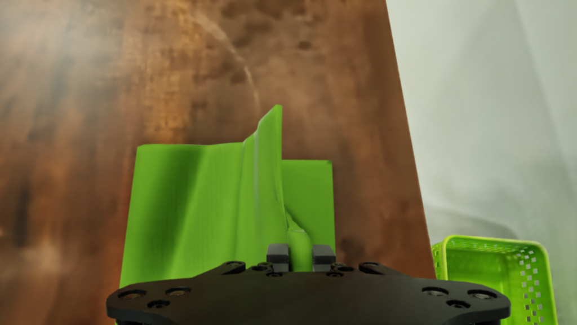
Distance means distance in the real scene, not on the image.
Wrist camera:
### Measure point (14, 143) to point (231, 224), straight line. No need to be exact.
Roughly 13 cm

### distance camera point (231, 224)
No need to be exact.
Roughly 22 cm

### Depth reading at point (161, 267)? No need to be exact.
Roughly 22 cm

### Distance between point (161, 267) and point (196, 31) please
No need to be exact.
Roughly 16 cm

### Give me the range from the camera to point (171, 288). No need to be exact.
Roughly 10 cm

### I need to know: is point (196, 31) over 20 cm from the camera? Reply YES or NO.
YES

